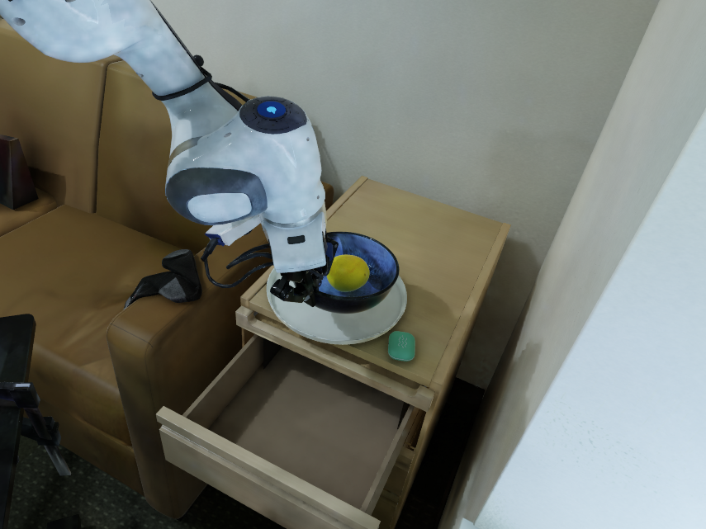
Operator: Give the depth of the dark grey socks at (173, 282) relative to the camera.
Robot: Roughly 100.2 cm from the viewpoint.
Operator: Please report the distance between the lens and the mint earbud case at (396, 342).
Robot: I'd estimate 89.2 cm.
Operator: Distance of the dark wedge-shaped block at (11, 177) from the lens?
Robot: Around 148.9 cm.
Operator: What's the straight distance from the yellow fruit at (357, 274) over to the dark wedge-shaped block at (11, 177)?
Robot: About 120.5 cm.
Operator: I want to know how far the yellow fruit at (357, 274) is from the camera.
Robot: It's roughly 85.6 cm from the lens.
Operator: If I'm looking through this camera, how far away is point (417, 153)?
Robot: Maybe 130.8 cm.
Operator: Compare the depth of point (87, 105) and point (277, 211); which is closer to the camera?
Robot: Point (277, 211).
